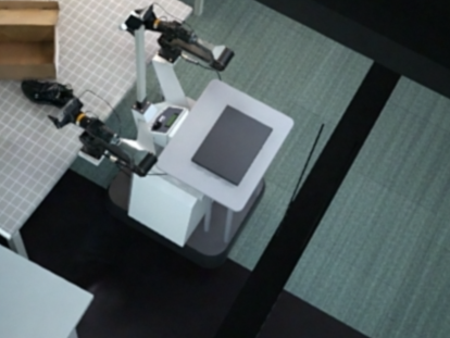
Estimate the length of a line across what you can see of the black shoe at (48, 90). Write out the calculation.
Actual size ≈ 10.6 cm
Opposite edges: (47, 105), (49, 81)
Size in pixels = √((49 - 47)² + (105 - 81)²) = 24 px
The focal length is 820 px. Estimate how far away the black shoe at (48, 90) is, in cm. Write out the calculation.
Distance = focal length · actual size / size in pixels = 820 · 10.6 / 24 = 362.2 cm
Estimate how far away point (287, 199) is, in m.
4.340
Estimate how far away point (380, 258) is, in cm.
424.1
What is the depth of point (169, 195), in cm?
371.2
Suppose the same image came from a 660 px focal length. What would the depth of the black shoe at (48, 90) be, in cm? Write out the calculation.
Distance = focal length · actual size / size in pixels = 660 · 10.6 / 24 = 291.5 cm
